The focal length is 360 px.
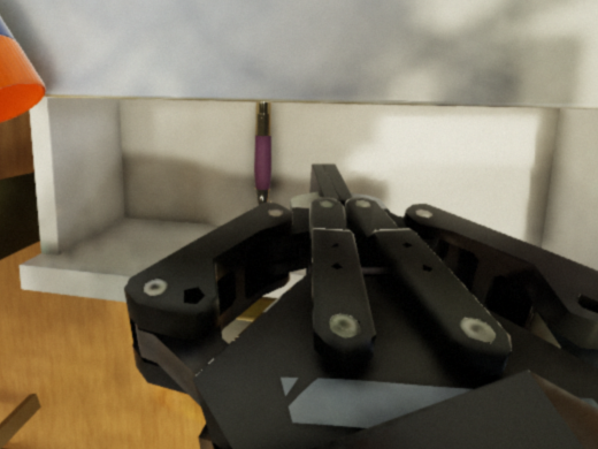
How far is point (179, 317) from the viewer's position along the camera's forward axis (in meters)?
0.082

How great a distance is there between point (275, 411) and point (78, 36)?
0.393ft

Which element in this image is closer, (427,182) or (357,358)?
(357,358)

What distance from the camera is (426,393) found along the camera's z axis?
75 mm

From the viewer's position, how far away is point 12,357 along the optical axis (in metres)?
1.086

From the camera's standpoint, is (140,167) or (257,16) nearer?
(257,16)

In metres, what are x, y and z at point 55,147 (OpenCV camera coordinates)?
(-0.145, -0.046, 0.186)

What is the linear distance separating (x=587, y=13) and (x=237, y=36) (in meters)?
0.092

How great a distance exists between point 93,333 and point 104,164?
0.989 metres

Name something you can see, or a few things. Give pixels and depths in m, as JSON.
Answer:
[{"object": "purple pen", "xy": [263, 113], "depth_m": 0.231}]

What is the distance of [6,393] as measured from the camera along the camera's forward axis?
113.2 cm

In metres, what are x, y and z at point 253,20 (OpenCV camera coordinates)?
(-0.015, -0.062, 0.097)

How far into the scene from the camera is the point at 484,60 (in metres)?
0.100

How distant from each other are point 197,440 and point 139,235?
1.076 metres

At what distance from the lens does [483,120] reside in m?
0.238

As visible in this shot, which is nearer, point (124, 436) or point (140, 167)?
point (140, 167)

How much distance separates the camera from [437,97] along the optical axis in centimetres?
10.3

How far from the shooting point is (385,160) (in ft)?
0.818
